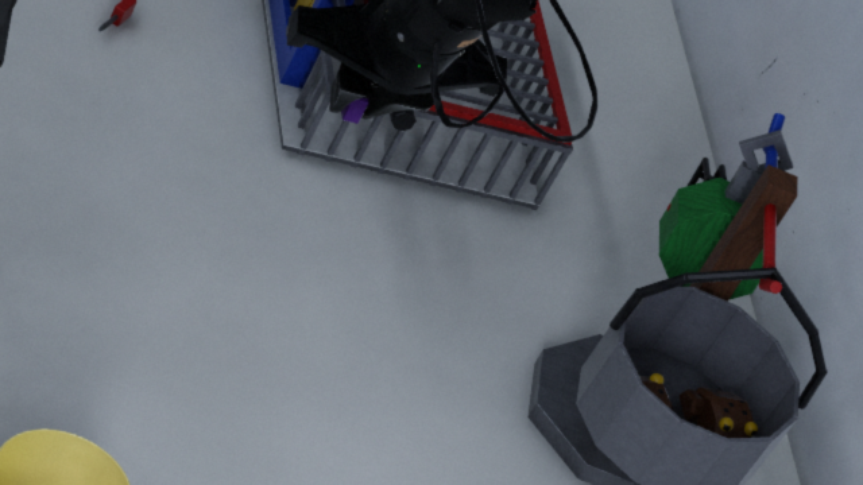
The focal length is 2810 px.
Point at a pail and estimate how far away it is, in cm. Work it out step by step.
Position in the image: (713, 341)
Endpoints: (624, 472), (779, 273)
Size in pixels = √((779 − 624)² + (472 − 273)²) = 252 px
Physical size ≈ 15.2 cm
Distance = focal length × physical size / size in pixels = 2810 × 15.2 / 252 = 169.5 cm
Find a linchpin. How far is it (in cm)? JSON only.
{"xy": [116, 15], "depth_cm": 191.6}
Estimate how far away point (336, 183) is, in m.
1.896
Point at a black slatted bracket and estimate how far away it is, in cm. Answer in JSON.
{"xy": [707, 174], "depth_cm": 179.0}
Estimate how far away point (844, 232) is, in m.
1.892
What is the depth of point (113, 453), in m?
1.626
